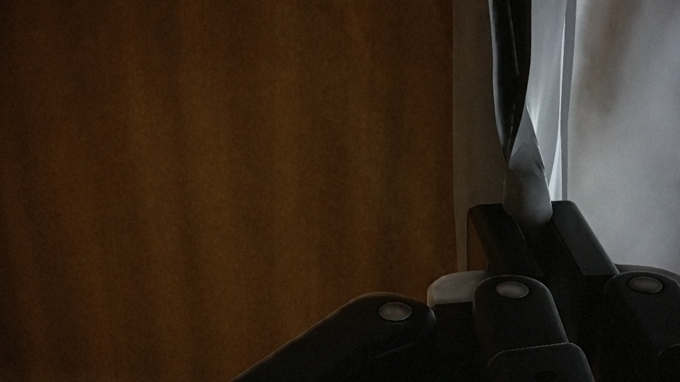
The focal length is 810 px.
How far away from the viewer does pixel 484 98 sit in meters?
0.195

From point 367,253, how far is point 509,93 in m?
0.209

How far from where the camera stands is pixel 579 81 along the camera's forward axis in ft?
1.110

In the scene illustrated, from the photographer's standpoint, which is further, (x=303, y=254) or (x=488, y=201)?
(x=303, y=254)

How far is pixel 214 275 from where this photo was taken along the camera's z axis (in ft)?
1.223

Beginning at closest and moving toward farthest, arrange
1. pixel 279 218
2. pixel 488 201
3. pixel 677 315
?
pixel 677 315, pixel 488 201, pixel 279 218

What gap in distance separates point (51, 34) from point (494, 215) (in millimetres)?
235

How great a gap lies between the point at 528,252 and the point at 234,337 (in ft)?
0.875

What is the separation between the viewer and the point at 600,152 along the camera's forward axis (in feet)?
1.130

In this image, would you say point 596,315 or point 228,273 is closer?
point 596,315

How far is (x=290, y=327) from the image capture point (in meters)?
0.383

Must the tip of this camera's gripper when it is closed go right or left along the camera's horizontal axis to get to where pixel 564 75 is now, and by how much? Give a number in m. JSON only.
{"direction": "right", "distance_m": 0.043}

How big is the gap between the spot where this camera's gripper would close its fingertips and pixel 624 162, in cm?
19.7

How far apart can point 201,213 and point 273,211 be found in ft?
0.106

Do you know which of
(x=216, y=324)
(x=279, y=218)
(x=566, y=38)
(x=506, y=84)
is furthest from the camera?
(x=216, y=324)

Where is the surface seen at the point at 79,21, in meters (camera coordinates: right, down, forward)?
(-0.105, -0.068, 0.324)

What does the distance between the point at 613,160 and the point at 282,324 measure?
6.59 inches

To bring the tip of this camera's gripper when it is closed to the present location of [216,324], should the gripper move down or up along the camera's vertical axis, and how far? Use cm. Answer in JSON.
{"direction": "down", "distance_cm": 5.2}

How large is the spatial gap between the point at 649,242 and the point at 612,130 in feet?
0.192

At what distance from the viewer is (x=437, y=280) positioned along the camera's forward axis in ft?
0.454

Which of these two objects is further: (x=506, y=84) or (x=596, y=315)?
(x=506, y=84)

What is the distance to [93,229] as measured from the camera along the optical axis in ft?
1.199

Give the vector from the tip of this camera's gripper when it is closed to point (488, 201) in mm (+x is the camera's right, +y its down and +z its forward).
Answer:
(0, -9, 35)

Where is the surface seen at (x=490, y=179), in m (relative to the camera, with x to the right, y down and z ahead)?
(0.037, -0.003, 0.200)

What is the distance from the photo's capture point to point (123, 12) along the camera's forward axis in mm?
322

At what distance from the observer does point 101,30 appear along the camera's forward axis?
32.5 centimetres

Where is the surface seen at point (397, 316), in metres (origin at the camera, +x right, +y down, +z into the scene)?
(0.008, 0.018, 0.117)
